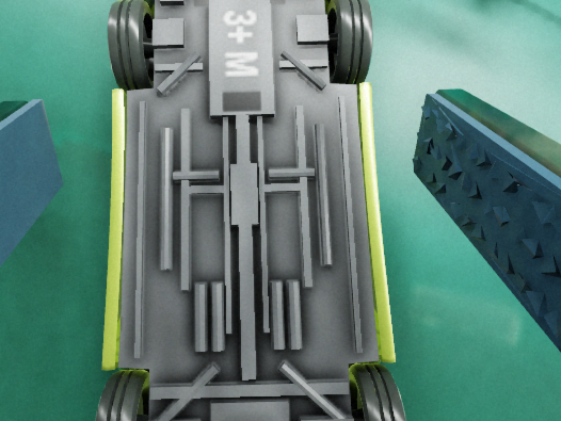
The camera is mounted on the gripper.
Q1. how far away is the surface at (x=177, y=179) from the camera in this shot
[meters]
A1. I'd say 0.084 m.

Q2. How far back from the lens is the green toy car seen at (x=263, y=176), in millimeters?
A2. Around 86 mm.

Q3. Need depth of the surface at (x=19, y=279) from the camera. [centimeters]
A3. About 11.7 cm.

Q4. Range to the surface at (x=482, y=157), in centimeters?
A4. About 7.1 cm.

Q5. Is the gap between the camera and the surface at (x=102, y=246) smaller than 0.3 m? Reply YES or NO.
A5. YES

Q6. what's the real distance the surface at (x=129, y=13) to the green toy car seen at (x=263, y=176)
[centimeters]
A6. About 4.3 cm apart.

